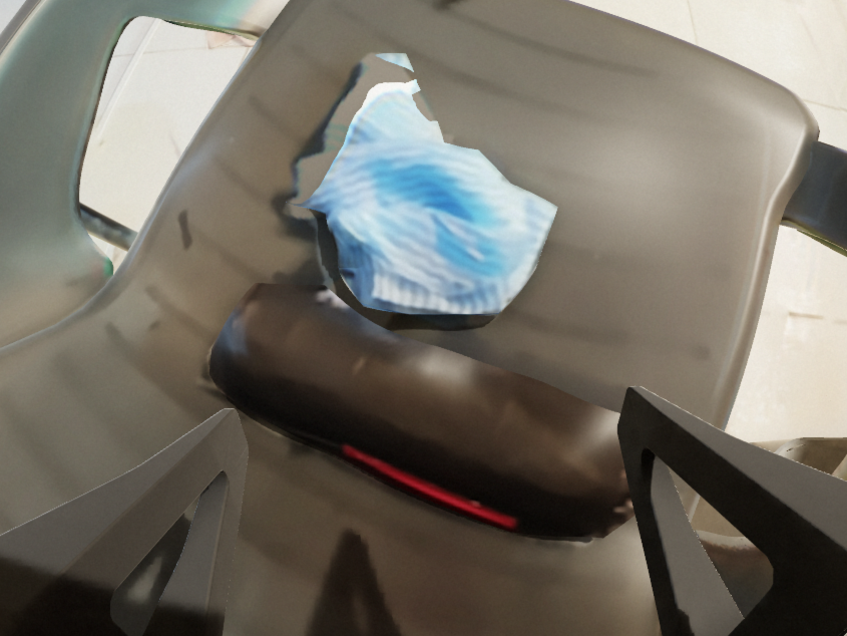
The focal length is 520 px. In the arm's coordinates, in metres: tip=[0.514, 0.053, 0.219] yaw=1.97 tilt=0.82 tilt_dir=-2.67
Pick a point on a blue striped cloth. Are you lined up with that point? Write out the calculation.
Blue striped cloth: at (457, 237)
Going straight down, the gripper lands at: (454, 438)
Offset right in the image ≈ 0.006 m
Offset up in the image ≈ 0.099 m
Image right, in the arm's axes = (cos(yaw), sin(yaw)) = (cos(1.97), sin(1.97)) = (-0.389, 0.921)
Image up, in the arm's axes = (-sin(yaw), cos(yaw)) = (-0.921, -0.389)
Move = offset right * image right + offset up * image up = 0.006 * (-0.389, 0.921) + 0.099 * (-0.921, -0.389) = (-0.094, -0.033) m
Target = tip + move = (0.514, 0.053) + (-0.094, -0.033) = (0.420, 0.020) m
Distance to move = sqrt((-0.094)^2 + (-0.033)^2) = 0.100 m
Lined up (within 0.02 m)? 0.100 >= 0.02, so no
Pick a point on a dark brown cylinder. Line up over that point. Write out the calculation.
Dark brown cylinder: at (573, 472)
Going straight down, the gripper lands at: (454, 438)
Offset right in the image ≈ 0.055 m
Offset up in the image ≈ -0.021 m
Image right, in the arm's axes = (cos(yaw), sin(yaw)) = (cos(1.97), sin(1.97)) = (-0.389, 0.921)
Image up, in the arm's axes = (-sin(yaw), cos(yaw)) = (-0.921, -0.389)
Move = offset right * image right + offset up * image up = 0.055 * (-0.389, 0.921) + (-0.021) * (-0.921, -0.389) = (-0.002, 0.059) m
Target = tip + move = (0.514, 0.053) + (-0.002, 0.059) = (0.512, 0.112) m
Distance to move = sqrt((-0.002)^2 + 0.059^2) = 0.059 m
Lined up already (within 0.02 m)? 0.059 >= 0.02, so no
